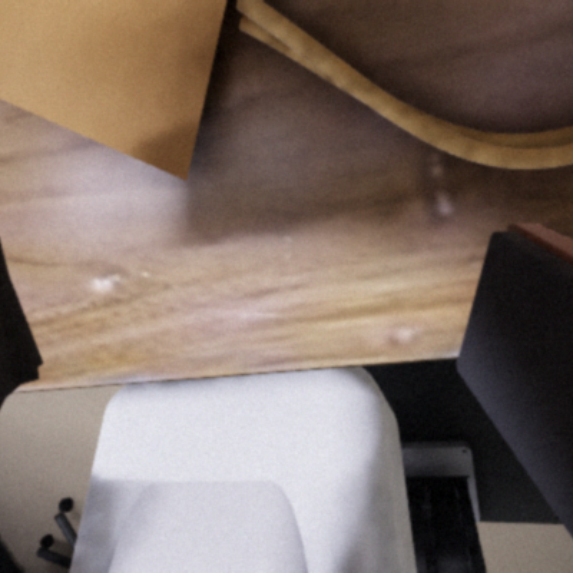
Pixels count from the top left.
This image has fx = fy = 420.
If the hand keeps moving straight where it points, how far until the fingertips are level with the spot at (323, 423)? 214 millimeters
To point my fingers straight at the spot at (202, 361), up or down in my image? down
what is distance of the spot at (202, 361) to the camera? 120 millimeters
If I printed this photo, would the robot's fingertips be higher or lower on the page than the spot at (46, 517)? higher
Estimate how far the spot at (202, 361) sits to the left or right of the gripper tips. left by 15 millimeters
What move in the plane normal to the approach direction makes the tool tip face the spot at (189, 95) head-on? left by 12 millimeters, then up by 29 millimeters
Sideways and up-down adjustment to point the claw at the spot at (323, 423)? right by 55 millimeters, then down by 236 millimeters
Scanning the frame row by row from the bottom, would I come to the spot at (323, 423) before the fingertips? yes
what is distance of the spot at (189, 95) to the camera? 81 millimeters
